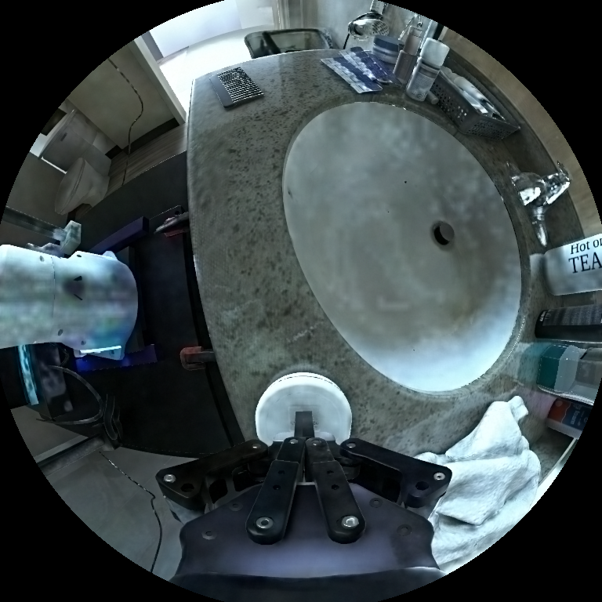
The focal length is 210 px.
(1) The white capped small bottle at (415,92) to the wide toothed comb at (230,82), how far (inches)?
Solution: 11.7 inches
(2) Can you tell how far the point at (106,242) is from the camera (inches)?
Solution: 11.0 inches
(3) Which has more distance from the camera: the wide toothed comb at (230,82) or the black bottle at (540,324)?
Solution: the wide toothed comb
(4) Roughly how far is the gray basket at (466,125) from the black bottle at (540,324) in the actual scene (inches)?
Solution: 12.2 inches
(5) If you measured straight from the point at (356,451) to the point at (215,188) with a ruler, what would you get (inches)?
Solution: 9.9 inches
(6) Distance of the point at (356,451) from the lens (inches)?
Solution: 3.2 inches
(7) Quick check: how far is the point at (349,156) from the point at (106,242) (inches)?
Solution: 18.6 inches
(8) quick q: the gray basket at (466,125) under 4 inches from the cam? (yes/no)
Solution: no
